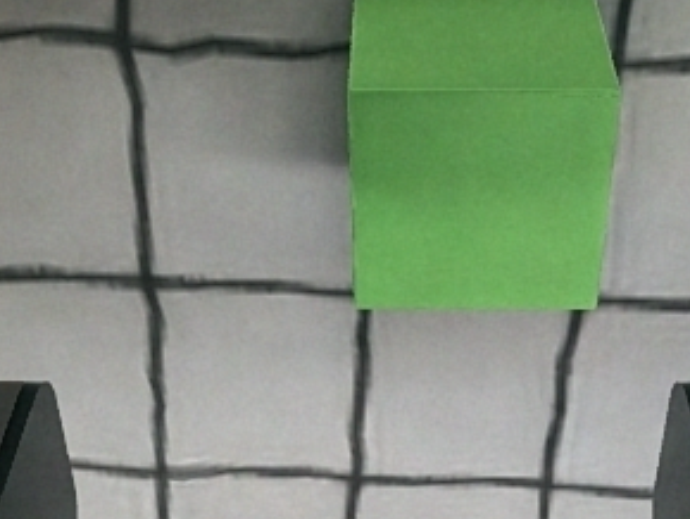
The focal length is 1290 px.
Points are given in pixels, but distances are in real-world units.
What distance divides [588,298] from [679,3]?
4.9 cm

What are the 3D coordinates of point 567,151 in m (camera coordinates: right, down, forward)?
(0.029, -0.014, 0.167)

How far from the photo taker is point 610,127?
16.4cm

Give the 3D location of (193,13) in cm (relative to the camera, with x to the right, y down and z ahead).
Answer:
(-2.3, -3.8, 19.8)

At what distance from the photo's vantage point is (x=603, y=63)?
167 millimetres

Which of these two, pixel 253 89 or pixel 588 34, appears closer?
pixel 588 34

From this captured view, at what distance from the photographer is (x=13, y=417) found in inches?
4.52

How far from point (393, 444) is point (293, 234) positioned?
5.4 centimetres

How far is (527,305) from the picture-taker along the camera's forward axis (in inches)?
7.17

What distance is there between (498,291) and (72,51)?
7.7cm

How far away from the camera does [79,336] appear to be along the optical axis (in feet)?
0.78

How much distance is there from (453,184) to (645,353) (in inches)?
3.23

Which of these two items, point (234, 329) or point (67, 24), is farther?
point (234, 329)

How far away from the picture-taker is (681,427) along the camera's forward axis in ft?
0.38

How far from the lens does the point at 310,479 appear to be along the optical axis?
260 millimetres

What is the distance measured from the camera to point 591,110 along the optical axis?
0.534 feet

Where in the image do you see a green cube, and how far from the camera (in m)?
(469,201), 0.172 m

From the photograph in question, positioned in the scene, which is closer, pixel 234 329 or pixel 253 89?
pixel 253 89
